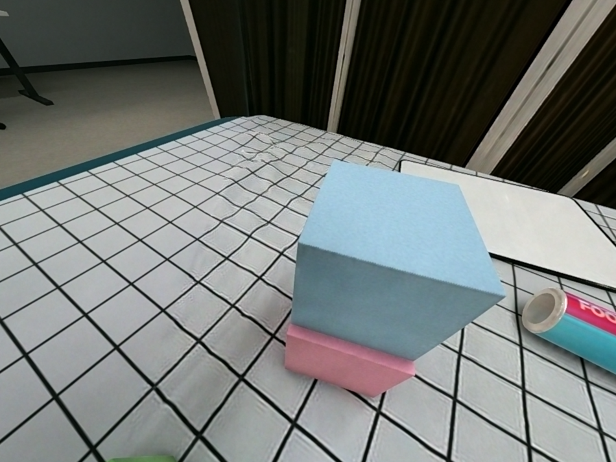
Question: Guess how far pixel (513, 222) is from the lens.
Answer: approximately 334 mm

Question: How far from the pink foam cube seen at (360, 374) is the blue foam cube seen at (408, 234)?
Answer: approximately 101 mm

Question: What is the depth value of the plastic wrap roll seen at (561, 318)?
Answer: approximately 185 mm

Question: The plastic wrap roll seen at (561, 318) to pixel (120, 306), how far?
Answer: approximately 379 mm

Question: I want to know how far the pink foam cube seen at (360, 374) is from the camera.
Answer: approximately 136 mm

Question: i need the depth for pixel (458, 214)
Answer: approximately 101 mm

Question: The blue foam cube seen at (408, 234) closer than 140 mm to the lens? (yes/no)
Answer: yes

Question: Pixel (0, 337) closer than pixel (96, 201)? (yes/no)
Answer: yes

